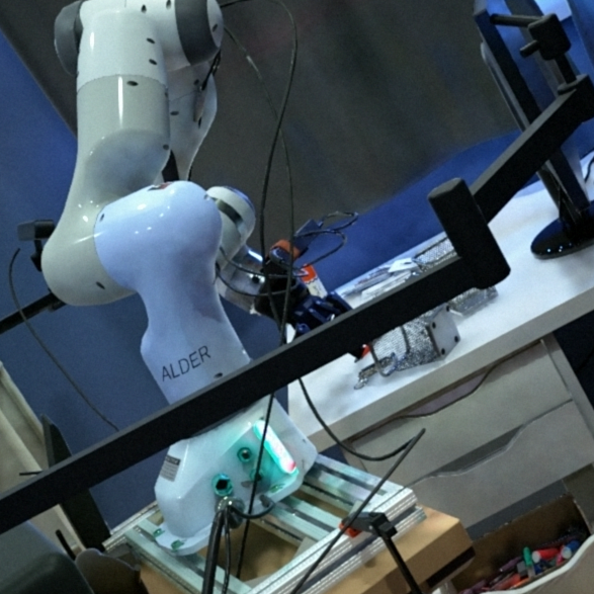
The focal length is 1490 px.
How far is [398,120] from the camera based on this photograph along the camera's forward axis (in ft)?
9.173

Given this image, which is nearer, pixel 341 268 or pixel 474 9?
pixel 474 9

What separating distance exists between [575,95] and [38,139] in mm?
1600

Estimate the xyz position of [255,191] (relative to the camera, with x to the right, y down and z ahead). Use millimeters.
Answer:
(-79, -201, 2854)

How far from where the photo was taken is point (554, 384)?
2241 mm

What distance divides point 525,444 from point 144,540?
2.119 feet

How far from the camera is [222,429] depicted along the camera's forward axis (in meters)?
1.749

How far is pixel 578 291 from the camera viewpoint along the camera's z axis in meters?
2.190

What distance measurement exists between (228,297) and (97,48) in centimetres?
59.0

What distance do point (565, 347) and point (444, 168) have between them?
1.451 feet

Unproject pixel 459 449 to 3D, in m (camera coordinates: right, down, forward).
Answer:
(0.247, 0.232, 2.261)

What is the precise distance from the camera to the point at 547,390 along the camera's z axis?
2243 millimetres

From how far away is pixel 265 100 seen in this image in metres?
2.801

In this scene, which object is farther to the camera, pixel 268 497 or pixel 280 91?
pixel 280 91

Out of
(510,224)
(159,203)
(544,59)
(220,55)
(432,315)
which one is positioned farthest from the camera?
(510,224)

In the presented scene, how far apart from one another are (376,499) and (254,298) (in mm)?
660

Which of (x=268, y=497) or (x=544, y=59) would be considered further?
(x=268, y=497)

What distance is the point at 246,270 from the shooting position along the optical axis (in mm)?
1997

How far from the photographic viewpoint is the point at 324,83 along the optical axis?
107.63 inches

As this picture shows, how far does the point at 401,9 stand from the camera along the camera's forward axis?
9.125ft

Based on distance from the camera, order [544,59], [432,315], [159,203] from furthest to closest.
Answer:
[432,315] → [159,203] → [544,59]

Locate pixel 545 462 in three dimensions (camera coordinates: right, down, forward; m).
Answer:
(0.378, 0.252, 2.263)

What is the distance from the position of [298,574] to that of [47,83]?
1.421 m
